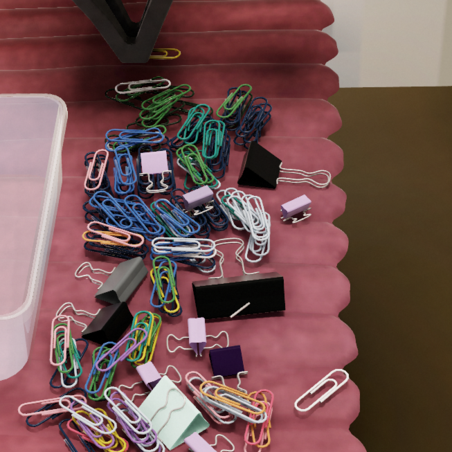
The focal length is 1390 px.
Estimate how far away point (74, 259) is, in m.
0.655
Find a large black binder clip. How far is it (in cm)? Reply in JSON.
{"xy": [248, 302], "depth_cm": 61.1}
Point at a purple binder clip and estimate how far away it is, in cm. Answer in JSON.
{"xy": [149, 164], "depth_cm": 67.4}
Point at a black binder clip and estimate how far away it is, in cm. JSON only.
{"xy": [264, 163], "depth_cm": 67.4}
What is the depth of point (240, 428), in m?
0.577
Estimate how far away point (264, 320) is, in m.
0.614
